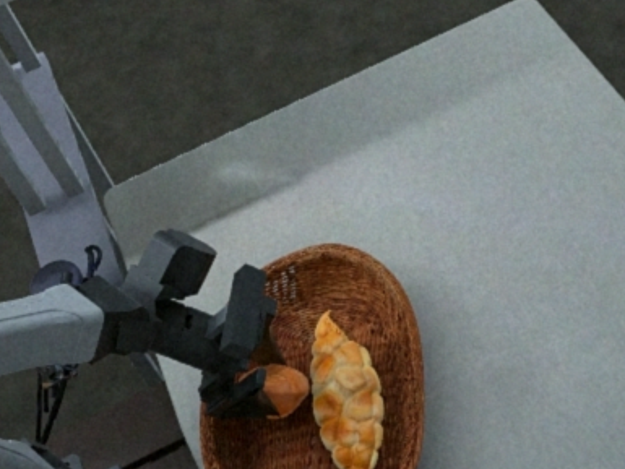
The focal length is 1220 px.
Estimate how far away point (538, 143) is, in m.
1.53
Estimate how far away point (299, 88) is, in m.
2.78
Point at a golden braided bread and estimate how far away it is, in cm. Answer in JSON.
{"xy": [349, 367], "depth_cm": 132.8}
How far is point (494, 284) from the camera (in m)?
1.41
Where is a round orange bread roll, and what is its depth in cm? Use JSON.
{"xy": [286, 382], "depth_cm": 131.9}
